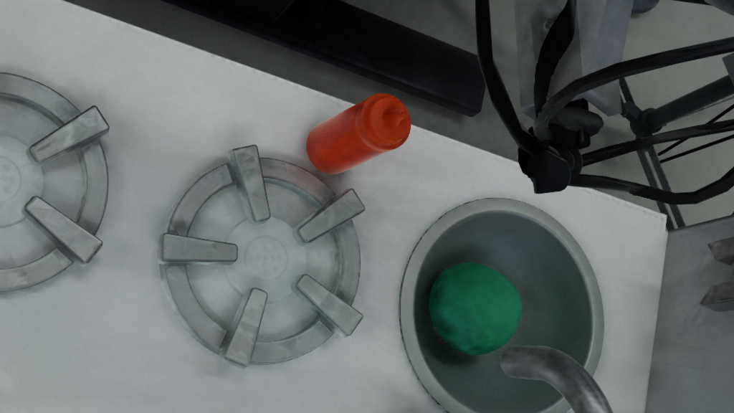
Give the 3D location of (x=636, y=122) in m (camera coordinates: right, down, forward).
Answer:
(0.326, -0.102, 1.352)

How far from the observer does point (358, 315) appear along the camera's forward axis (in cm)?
71.2

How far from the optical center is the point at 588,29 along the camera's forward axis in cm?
44.7

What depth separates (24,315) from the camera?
0.66 m

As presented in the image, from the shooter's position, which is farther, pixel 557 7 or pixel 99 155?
pixel 99 155

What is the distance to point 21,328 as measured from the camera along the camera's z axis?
2.143 ft

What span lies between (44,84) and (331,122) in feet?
0.58

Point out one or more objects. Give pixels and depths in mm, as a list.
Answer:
- red sauce bottle [360,141]: 678 mm
- faucet spout [548,370]: 631 mm

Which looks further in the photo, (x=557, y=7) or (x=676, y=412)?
(x=676, y=412)

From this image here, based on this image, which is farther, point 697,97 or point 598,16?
point 697,97

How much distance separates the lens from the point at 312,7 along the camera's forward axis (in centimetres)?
123.3

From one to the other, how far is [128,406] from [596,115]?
0.36 metres

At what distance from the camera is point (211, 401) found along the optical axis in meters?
0.69

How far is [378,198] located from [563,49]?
13.15 inches

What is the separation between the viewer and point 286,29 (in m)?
1.22

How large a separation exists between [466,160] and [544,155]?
0.35m

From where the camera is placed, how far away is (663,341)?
824mm

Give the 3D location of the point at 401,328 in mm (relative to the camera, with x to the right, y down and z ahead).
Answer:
(23, 82, 749)
